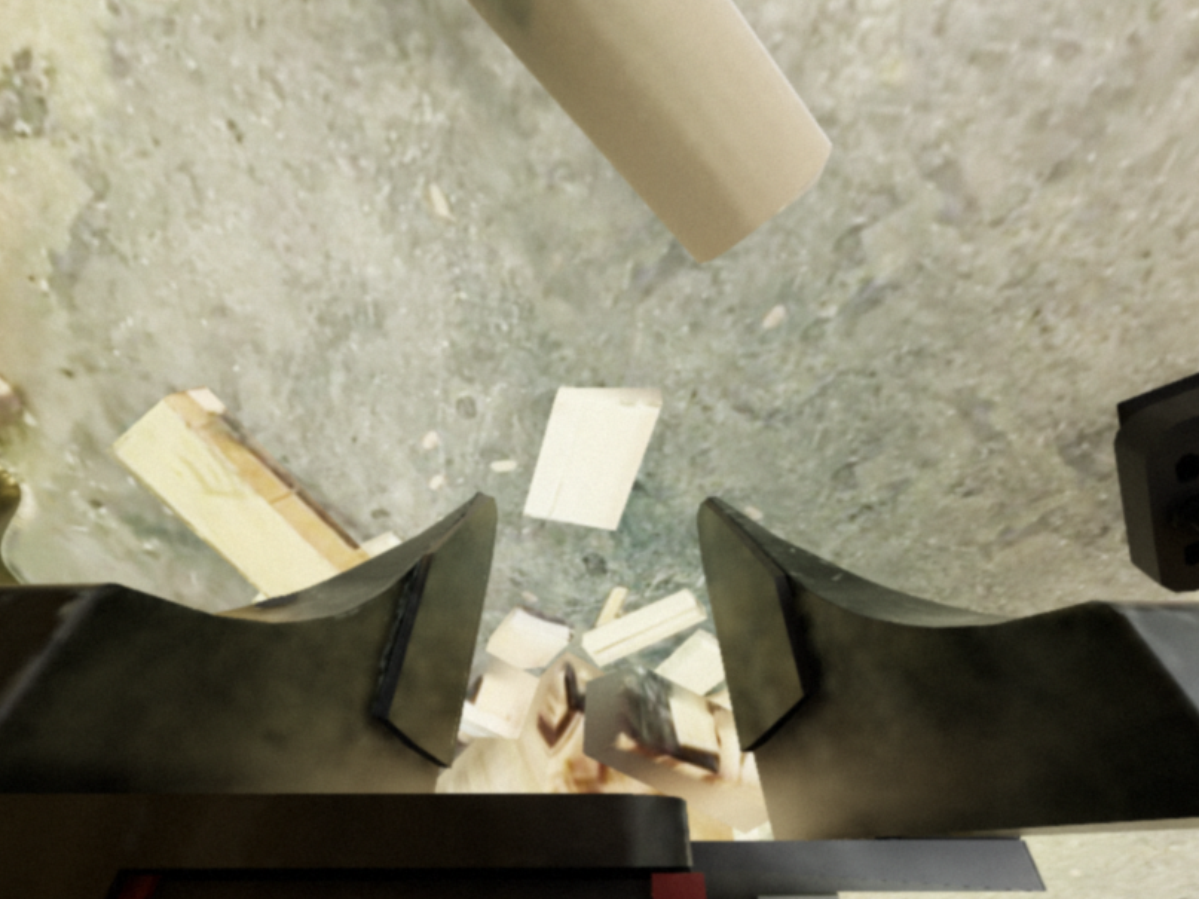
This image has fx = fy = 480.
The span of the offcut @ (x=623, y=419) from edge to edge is 3.2 cm.
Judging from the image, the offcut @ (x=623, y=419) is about 5.1 cm long.
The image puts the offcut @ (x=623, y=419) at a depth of 15.1 cm.
